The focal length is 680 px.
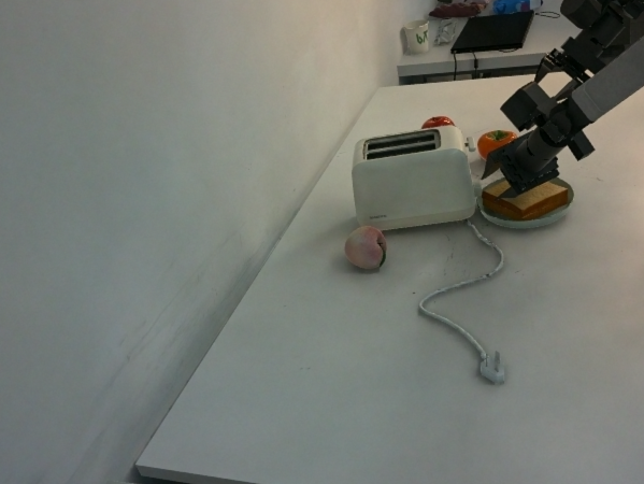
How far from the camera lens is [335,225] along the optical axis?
1.426 meters

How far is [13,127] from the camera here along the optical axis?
0.794m

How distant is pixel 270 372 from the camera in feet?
3.562

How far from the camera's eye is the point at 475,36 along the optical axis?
2262 millimetres

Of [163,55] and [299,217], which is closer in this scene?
[163,55]

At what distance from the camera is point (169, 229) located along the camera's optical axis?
108.0 centimetres

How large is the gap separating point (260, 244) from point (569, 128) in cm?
61.8

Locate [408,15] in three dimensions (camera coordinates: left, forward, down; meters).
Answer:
(-0.295, 2.353, -0.777)

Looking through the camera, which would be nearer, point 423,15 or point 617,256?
point 617,256

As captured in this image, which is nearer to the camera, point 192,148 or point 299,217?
point 192,148

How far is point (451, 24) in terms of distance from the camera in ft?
7.976

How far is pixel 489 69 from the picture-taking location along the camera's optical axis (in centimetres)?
221.2

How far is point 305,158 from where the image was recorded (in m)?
1.569

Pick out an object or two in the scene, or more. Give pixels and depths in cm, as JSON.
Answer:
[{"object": "white power cord", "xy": [489, 370], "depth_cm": 96.9}, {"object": "pink peach", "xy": [365, 240], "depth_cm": 123.0}, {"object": "blue plastic package", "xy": [535, 2], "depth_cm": 240.0}, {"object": "laptop", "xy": [494, 39], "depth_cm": 219.7}, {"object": "light green plate", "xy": [544, 219], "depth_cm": 124.9}, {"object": "white toaster", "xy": [428, 172], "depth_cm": 125.7}]

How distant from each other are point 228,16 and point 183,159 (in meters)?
0.308

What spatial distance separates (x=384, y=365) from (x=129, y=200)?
45.3 cm

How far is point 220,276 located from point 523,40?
1397 millimetres

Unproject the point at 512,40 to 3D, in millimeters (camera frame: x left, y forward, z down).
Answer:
(-598, 2153, -633)
